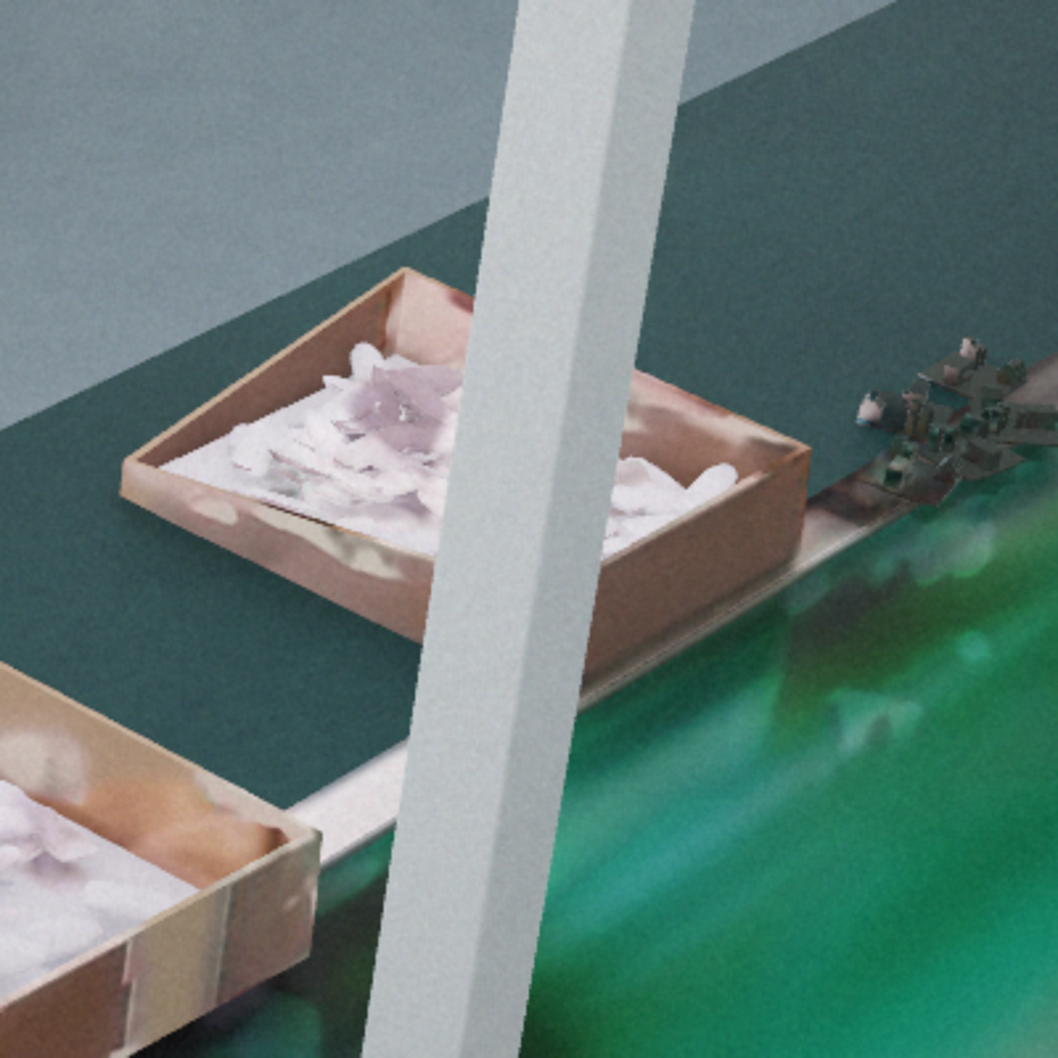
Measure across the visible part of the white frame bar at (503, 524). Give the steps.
Actual size ≈ 5.3 cm
Opposite edges: (441, 515), (605, 540)
Size in pixels = √((605 - 441)² + (540 - 515)²) = 166 px
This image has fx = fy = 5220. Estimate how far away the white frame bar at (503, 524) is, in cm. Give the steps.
Distance = focal length × actual size / size in pixels = 5220 × 5.3 / 166 = 166.7 cm
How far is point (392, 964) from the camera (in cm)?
169.5
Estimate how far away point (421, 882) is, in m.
1.675
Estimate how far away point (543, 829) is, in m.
1.673
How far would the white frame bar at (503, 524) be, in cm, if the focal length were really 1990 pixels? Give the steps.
Distance = focal length × actual size / size in pixels = 1990 × 5.3 / 166 = 63.5 cm
